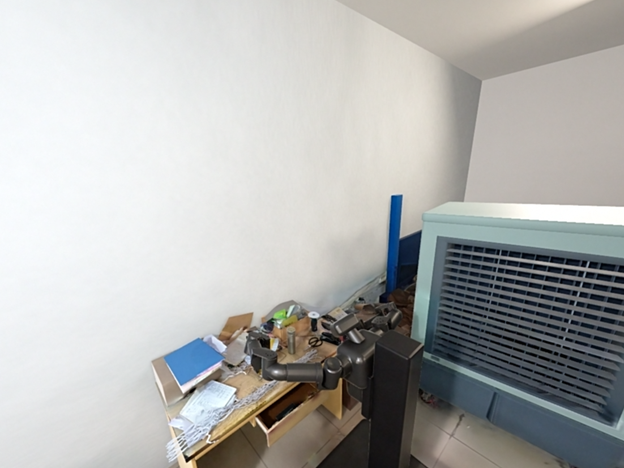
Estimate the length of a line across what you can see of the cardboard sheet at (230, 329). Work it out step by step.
Real size: about 32.5 cm
Endpoints: (218, 338), (253, 314)
Size in the image = sqrt((253 - 218)^2 + (338 - 314)^2) = 42 px
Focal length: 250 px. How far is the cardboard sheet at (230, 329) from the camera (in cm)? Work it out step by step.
Depth = focal length * real size / size in the image = 250 * 32.5 / 42 = 193.5 cm
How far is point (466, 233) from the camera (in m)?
1.630
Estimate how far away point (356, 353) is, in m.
1.232
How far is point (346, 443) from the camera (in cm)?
166.3
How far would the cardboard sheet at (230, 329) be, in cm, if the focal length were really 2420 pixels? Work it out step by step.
Depth = focal length * real size / size in the image = 2420 * 32.5 / 42 = 1872.6 cm
